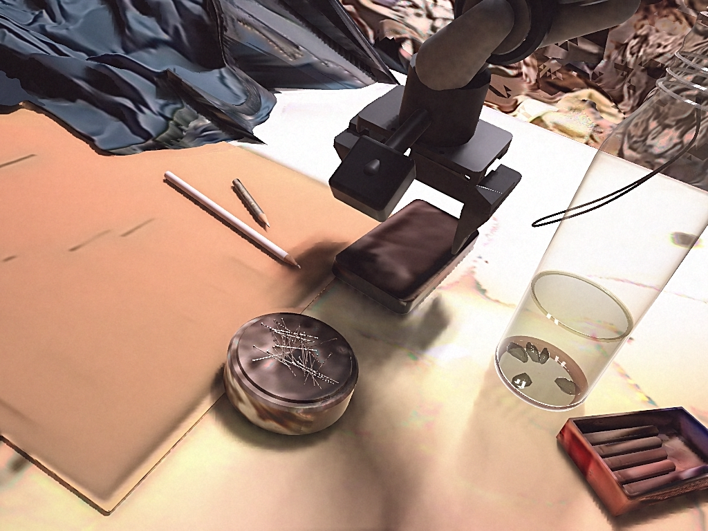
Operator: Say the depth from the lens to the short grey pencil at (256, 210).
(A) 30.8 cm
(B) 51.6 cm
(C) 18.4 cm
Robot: B
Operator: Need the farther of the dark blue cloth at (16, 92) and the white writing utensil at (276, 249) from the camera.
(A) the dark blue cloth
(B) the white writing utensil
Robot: A
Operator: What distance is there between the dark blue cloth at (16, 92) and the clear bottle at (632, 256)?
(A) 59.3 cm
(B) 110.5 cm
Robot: A
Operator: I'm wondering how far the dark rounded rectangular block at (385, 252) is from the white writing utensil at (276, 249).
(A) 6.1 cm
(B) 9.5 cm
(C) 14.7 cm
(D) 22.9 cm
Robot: B
